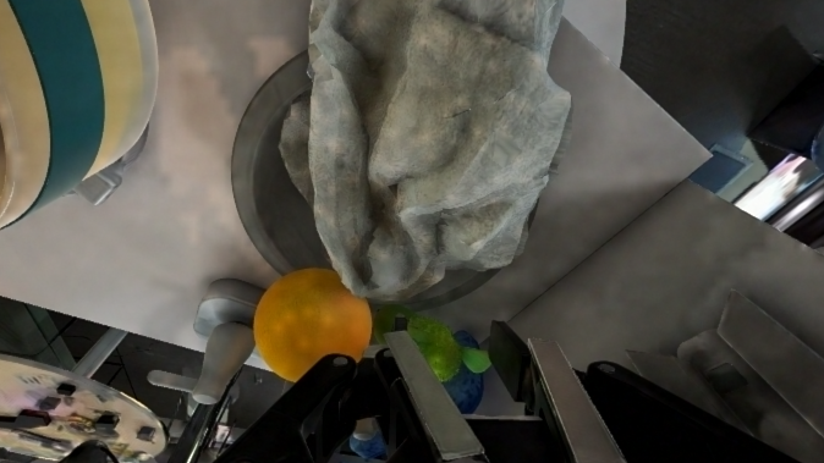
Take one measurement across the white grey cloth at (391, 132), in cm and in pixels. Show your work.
Physical size ≈ 12.9 cm
Endpoints: (281, 132), (572, 132)
Apparent size = 572 − 281 = 291 px
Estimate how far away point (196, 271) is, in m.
0.199
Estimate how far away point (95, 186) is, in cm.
13.4
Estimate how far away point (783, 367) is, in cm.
9.5
